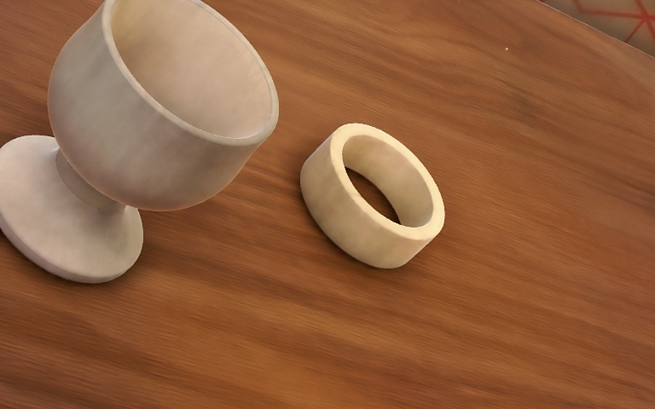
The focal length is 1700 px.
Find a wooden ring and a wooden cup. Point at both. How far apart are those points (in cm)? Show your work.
Wooden ring: at (355, 213), depth ≈ 46.1 cm
Wooden cup: at (182, 102), depth ≈ 39.6 cm
Gap across the image ≈ 4.9 cm
Depth gap = 46.1 − 39.6 = 6.5 cm
Straight-line distance = √(gap across the image² + depth gap²) = √(4.9² + 6.5²) = 8.1 cm
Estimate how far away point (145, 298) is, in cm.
40.7
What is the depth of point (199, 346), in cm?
40.8
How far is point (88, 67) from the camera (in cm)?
36.2
